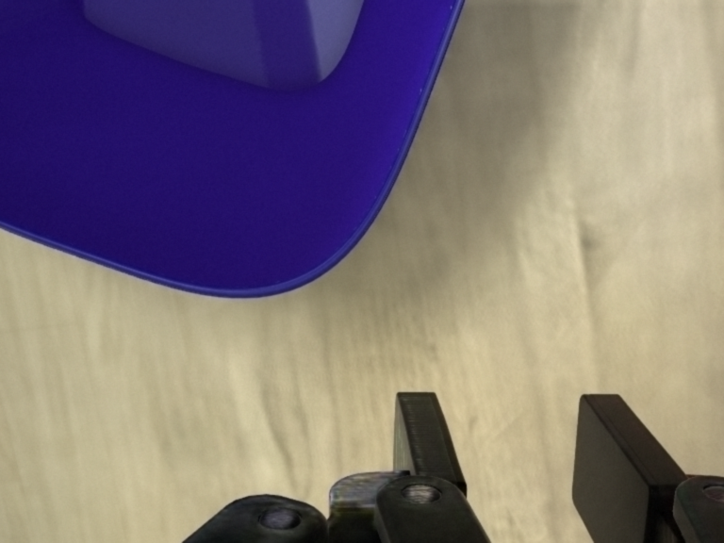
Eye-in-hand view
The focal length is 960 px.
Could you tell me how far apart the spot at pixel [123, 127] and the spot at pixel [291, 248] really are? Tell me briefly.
Roughly 8.0 cm in a straight line.
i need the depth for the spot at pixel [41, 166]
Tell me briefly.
Estimated at 27.7 cm.
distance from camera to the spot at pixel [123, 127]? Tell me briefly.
Estimated at 29.4 cm.
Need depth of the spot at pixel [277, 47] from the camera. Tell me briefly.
About 30.6 cm.
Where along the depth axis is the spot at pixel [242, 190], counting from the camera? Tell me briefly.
Looks like 27.7 cm.
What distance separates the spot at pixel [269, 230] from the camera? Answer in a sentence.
Its depth is about 26.2 cm.
